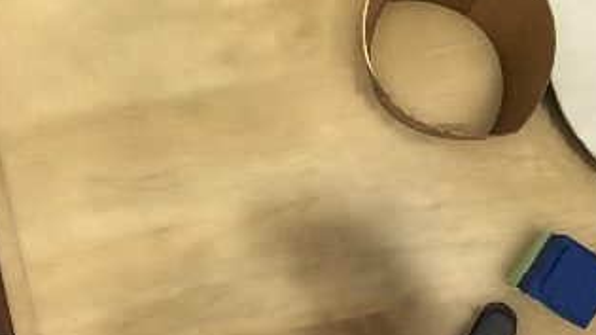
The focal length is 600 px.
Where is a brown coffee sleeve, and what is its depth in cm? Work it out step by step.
Pixel: (523, 52)
Edges: (363, 15), (554, 63)
Size in the image = √((554 - 363)² + (63 - 15)²) = 197 px
Actual size ≈ 8.4 cm
Distance = focal length · actual size / size in the image = 600 · 8.4 / 197 = 25.6 cm
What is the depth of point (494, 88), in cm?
30.7
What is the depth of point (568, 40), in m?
0.29
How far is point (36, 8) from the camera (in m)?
0.30
